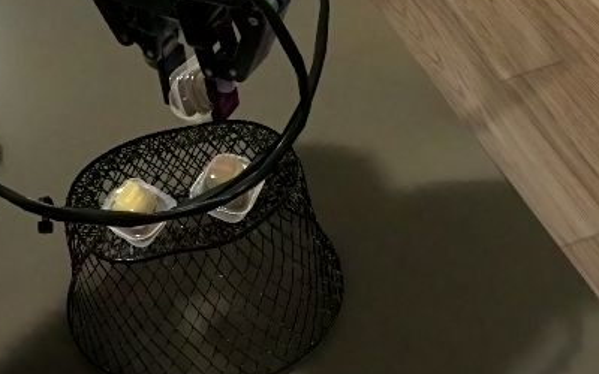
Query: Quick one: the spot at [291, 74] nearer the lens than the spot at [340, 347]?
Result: No.
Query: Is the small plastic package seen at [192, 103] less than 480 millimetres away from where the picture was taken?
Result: No.
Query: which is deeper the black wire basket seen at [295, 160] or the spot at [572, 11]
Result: The spot at [572, 11].
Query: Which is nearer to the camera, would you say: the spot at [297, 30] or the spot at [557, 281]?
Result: The spot at [557, 281].
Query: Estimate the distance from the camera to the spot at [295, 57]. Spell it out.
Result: Four hundred sixty-eight millimetres.
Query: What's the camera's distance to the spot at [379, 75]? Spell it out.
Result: Eight hundred eighty-two millimetres.
